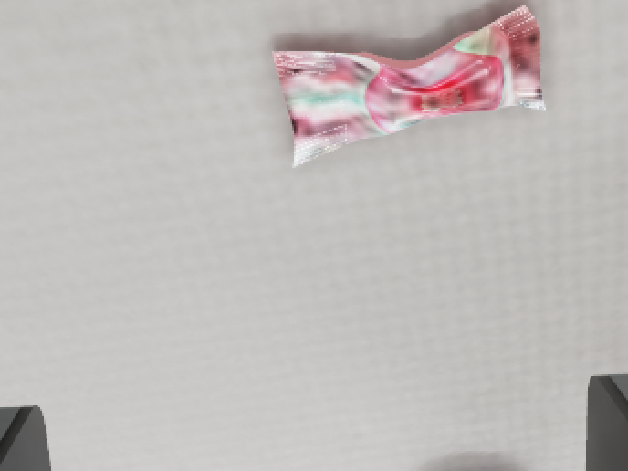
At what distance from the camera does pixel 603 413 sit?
14.2cm

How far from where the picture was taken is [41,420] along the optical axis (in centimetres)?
14.8

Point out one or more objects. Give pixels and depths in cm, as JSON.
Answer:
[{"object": "red candy packet", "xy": [389, 97], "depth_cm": 38.1}]

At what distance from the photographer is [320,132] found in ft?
1.330

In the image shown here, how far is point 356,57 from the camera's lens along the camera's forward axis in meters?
0.380

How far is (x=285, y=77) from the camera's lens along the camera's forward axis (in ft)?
1.268

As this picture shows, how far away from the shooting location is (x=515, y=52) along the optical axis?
15.07 inches
